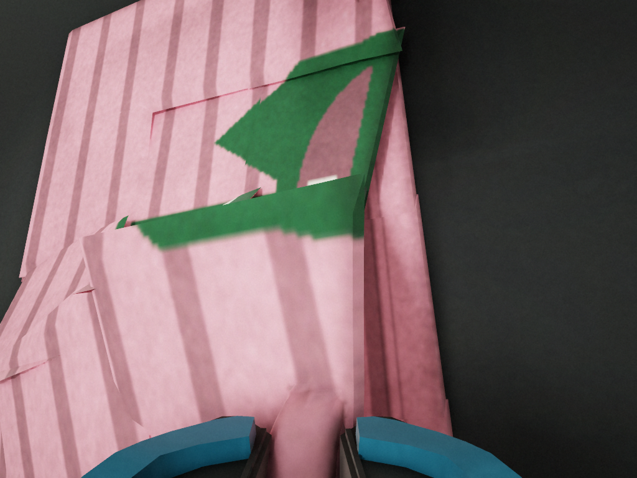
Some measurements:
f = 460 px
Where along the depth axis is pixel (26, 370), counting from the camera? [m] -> 0.141
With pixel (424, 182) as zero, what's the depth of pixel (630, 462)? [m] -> -0.051
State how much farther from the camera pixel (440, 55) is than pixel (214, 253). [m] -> 0.116
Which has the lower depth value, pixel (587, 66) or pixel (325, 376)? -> pixel (325, 376)
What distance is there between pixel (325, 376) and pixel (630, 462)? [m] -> 0.115
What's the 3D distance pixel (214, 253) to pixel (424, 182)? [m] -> 0.120
